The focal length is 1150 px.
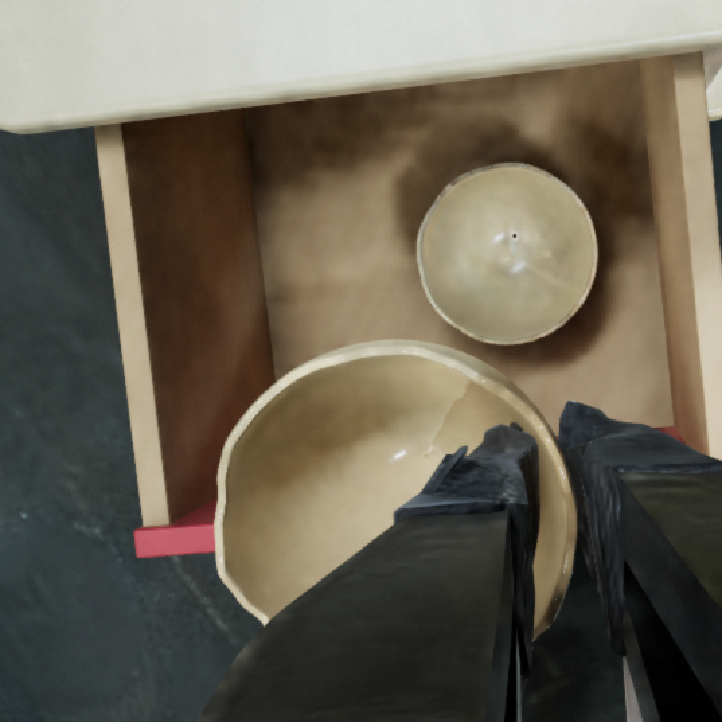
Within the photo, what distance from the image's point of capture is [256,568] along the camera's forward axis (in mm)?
146

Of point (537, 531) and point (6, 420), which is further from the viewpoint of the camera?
point (6, 420)

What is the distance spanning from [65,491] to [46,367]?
36mm

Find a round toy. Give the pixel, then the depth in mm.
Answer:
(507, 242), 295 mm

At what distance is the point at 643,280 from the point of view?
0.29 metres

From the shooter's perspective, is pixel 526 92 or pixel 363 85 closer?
pixel 363 85

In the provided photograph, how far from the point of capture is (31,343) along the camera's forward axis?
340 millimetres

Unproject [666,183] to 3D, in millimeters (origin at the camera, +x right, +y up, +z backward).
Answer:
(65, 38, -242)

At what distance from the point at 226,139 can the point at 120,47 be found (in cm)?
8.0

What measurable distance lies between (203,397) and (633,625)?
15.1 cm

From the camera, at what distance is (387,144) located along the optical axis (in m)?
0.30

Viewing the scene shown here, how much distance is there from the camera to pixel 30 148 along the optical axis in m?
0.34

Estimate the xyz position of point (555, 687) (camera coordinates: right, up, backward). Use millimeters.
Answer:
(54, -91, -317)

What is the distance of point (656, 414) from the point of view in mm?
293

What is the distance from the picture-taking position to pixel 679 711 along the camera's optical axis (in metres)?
0.11

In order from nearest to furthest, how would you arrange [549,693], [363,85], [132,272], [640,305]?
[363,85], [132,272], [640,305], [549,693]

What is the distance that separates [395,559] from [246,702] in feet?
0.09

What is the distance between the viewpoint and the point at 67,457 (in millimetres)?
340
